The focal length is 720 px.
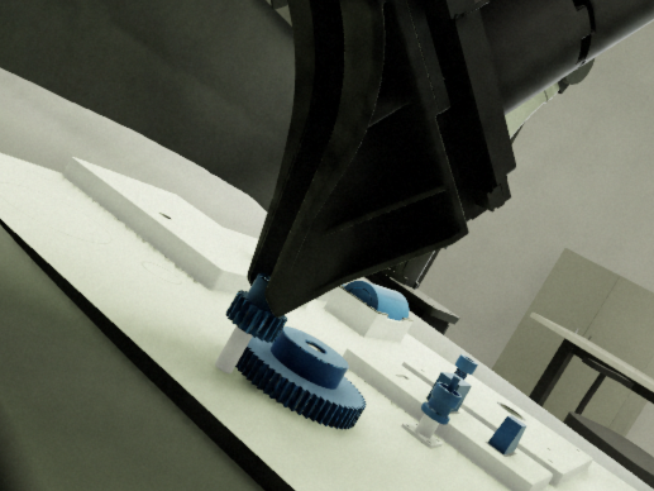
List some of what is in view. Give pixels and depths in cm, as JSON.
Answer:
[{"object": "large blue cylinder", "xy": [366, 290], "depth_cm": 50.7}, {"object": "large blue gear", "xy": [306, 367], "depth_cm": 29.4}]

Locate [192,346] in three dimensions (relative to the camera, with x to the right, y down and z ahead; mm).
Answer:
(-54, 40, 289)

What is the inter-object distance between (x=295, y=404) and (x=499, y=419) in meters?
0.202

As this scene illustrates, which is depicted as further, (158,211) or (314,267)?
(158,211)

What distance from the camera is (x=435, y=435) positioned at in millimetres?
362

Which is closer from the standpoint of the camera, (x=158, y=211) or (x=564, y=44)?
(x=564, y=44)

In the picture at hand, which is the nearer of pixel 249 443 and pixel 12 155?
pixel 249 443

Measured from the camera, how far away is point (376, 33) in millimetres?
226

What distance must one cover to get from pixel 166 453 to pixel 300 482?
0.045m

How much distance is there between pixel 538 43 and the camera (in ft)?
0.863

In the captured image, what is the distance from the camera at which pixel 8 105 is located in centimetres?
65.1

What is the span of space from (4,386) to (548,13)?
0.220 m

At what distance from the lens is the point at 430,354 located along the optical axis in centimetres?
58.0

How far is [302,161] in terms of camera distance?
27.7cm

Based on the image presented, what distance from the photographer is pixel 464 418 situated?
0.391 meters

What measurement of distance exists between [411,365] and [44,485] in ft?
1.023

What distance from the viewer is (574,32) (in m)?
0.270

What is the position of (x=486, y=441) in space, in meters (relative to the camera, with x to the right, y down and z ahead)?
(0.081, 0.099, 0.369)
